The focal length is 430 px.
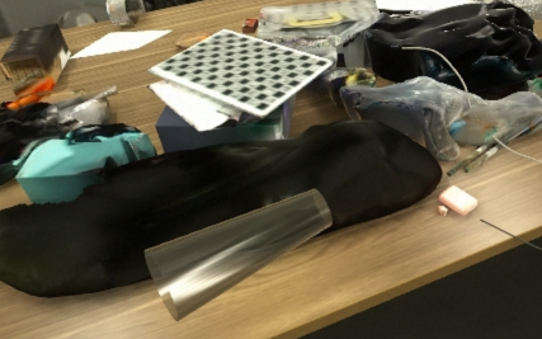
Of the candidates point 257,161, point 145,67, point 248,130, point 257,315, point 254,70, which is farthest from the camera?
point 145,67

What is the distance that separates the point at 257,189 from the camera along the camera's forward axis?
0.63 metres

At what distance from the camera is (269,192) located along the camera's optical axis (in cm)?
62.9

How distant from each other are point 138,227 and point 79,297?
12.7 centimetres

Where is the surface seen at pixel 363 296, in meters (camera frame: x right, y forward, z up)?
(0.124, 0.562, -0.169)

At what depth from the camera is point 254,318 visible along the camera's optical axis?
556mm

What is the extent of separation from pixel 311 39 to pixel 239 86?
1.005ft

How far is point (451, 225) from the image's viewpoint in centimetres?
63.7

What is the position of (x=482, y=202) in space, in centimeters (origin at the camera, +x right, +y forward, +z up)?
(33.7, 66.5, -5.2)

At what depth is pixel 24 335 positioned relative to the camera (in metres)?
0.57

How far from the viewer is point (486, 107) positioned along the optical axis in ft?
2.49

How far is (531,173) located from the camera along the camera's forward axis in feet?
2.31

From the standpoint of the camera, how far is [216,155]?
70.1 cm

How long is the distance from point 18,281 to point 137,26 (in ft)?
3.15

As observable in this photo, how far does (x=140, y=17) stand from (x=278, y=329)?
3.781 ft

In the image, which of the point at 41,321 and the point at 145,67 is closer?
the point at 41,321

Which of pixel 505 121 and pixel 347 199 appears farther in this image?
pixel 505 121
